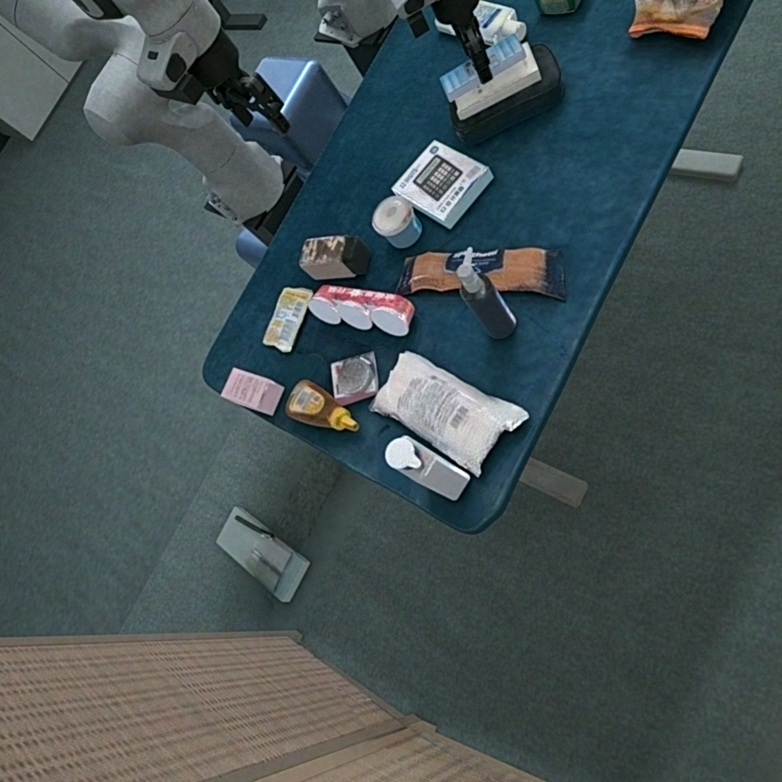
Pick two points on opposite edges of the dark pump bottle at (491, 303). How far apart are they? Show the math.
Real size ≈ 4.5 cm
Edges: (475, 315), (501, 298)
Apparent size = sqrt((501 - 475)^2 + (315 - 298)^2) = 31 px
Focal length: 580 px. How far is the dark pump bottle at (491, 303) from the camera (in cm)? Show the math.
Distance = focal length * real size / apparent size = 580 * 4.5 / 31 = 84.2 cm
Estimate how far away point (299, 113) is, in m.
1.364
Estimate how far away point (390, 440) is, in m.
0.946
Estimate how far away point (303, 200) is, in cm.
124.2
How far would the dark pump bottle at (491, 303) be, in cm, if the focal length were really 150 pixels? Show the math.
Distance = focal length * real size / apparent size = 150 * 4.5 / 31 = 21.8 cm
